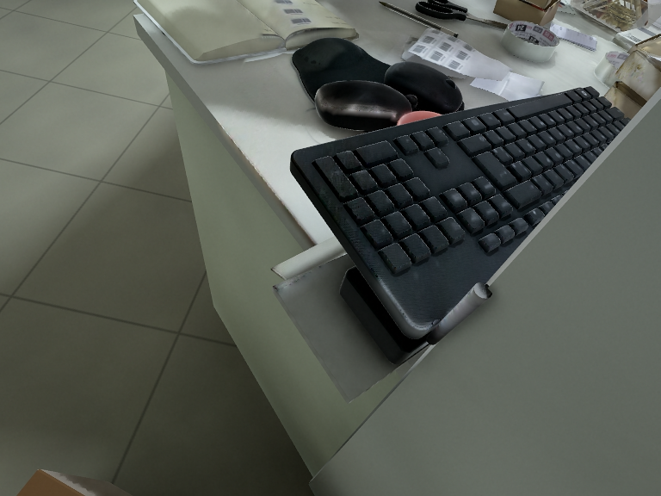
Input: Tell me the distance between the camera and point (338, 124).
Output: ~16.4in.
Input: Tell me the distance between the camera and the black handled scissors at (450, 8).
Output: ~25.5in.
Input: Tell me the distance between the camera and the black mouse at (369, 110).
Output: ~15.8in.
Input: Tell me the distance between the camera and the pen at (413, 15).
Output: ~23.9in.
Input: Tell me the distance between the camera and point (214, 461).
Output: ~34.2in.
